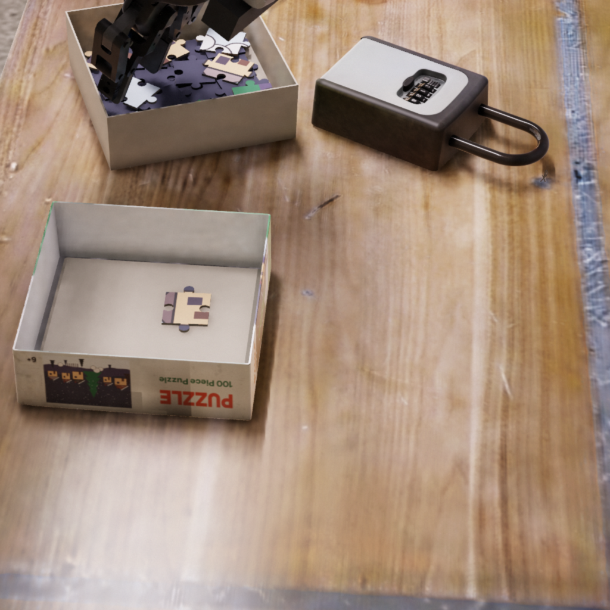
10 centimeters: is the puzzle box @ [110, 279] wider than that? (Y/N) Y
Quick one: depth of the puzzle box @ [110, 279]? 127 centimeters
